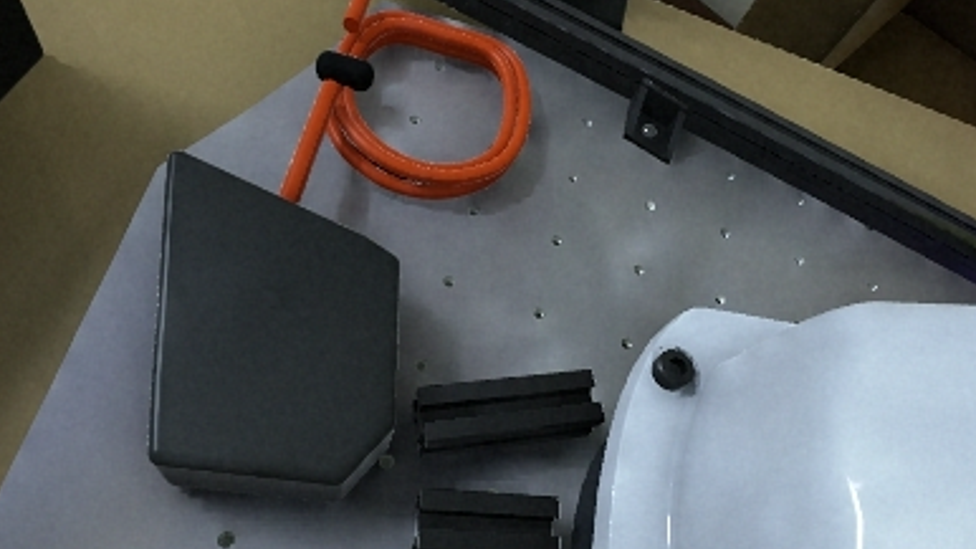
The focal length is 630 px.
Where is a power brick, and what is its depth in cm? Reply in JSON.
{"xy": [233, 383], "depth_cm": 19.6}
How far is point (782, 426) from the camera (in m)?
0.161
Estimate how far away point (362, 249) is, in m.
0.227
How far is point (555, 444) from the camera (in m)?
0.242
